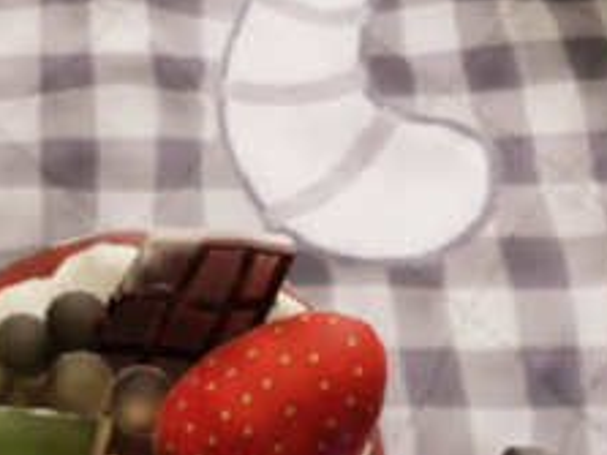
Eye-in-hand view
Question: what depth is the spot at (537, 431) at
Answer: 18 cm

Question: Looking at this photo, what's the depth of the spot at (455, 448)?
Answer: 17 cm

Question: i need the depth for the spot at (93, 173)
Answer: 17 cm

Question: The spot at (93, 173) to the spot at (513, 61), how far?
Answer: 8 cm

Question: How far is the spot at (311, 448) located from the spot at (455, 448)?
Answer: 8 cm

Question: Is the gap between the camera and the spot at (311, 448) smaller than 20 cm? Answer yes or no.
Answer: Yes

